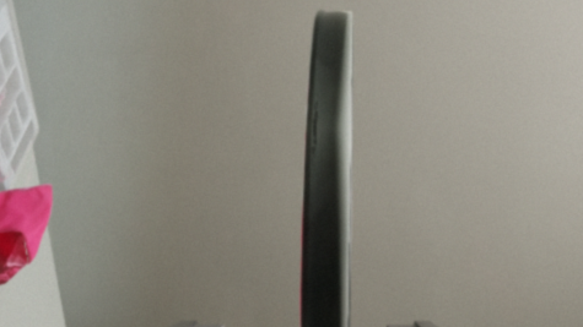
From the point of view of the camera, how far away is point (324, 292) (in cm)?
20.0

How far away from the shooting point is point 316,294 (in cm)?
20.0

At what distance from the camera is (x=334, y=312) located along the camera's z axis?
0.200m

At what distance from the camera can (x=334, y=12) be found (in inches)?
10.35
